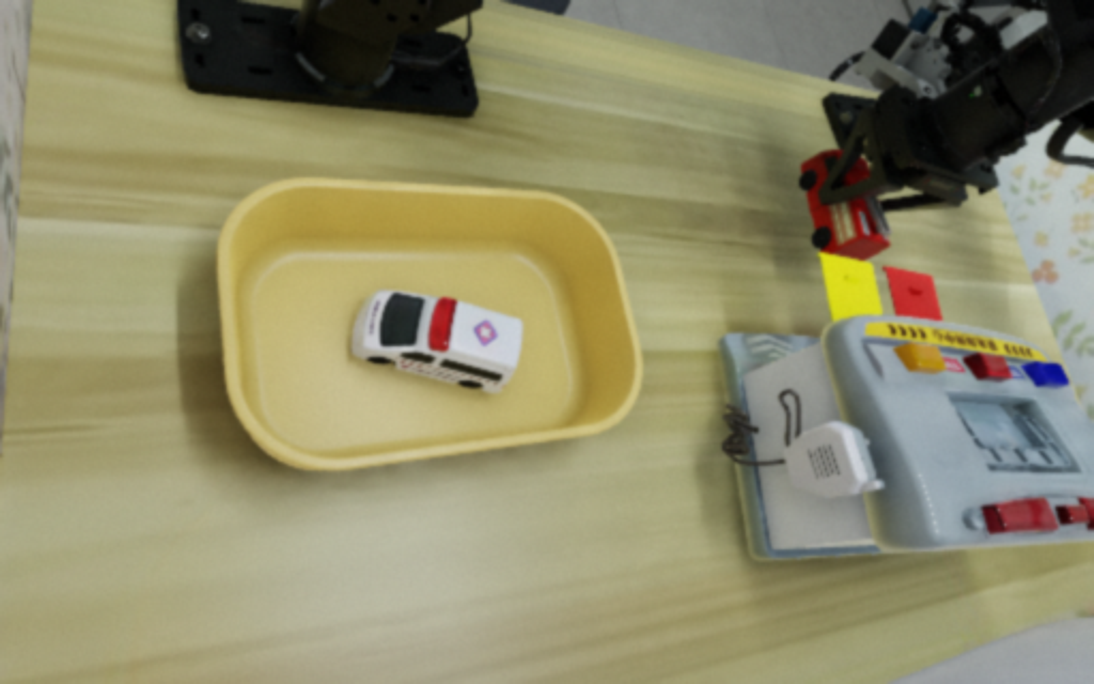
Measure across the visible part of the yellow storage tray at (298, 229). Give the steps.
True size ≈ 24.6 cm
Edge pixels: (222, 331), (627, 299)
Size in the image = √((627 − 222)² + (331 − 299)²) = 406 px
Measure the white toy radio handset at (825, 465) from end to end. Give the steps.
True size ≈ 5.2 cm
Edge pixels: (790, 477), (869, 451)
Size in the image = √((869 − 790)² + (477 − 451)²) = 83 px
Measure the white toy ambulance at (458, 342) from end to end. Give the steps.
True size ≈ 10.1 cm
Edge pixels: (357, 315), (518, 358)
Size in the image = √((518 − 357)² + (358 − 315)²) = 167 px
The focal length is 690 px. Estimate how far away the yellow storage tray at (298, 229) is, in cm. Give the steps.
Distance = focal length × true size ÷ size in the image = 690 × 24.6 ÷ 406 = 41.8 cm
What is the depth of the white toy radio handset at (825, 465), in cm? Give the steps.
Distance = focal length × true size ÷ size in the image = 690 × 5.2 ÷ 83 = 43.2 cm
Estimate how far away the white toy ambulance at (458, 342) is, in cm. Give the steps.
Distance = focal length × true size ÷ size in the image = 690 × 10.1 ÷ 167 = 41.7 cm
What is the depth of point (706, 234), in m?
0.603
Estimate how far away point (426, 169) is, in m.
0.496
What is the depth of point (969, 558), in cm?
61.4
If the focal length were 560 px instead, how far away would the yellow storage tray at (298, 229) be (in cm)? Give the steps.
Distance = focal length × true size ÷ size in the image = 560 × 24.6 ÷ 406 = 33.9 cm
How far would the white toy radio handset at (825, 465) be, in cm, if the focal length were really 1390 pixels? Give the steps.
Distance = focal length × true size ÷ size in the image = 1390 × 5.2 ÷ 83 = 87.1 cm
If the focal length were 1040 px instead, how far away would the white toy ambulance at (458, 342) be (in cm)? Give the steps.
Distance = focal length × true size ÷ size in the image = 1040 × 10.1 ÷ 167 = 62.9 cm
